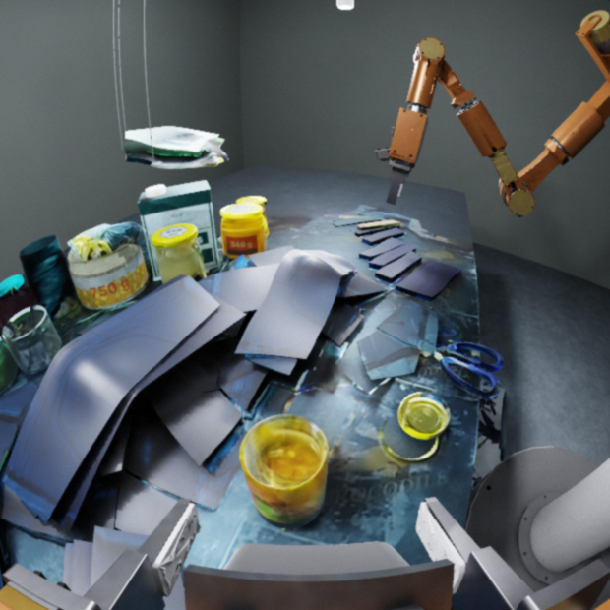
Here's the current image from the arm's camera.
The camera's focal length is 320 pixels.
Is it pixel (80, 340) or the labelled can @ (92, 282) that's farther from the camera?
The labelled can @ (92, 282), I'd say.
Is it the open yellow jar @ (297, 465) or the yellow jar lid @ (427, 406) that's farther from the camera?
The yellow jar lid, I'd say.
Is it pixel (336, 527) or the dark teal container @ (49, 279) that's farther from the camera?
The dark teal container @ (49, 279), I'd say.
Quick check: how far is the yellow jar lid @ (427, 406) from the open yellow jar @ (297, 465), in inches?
Best guess: 7.1 inches.
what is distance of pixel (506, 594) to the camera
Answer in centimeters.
Approximately 4.2 centimeters.
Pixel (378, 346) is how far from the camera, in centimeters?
Depth: 39.7 centimeters.
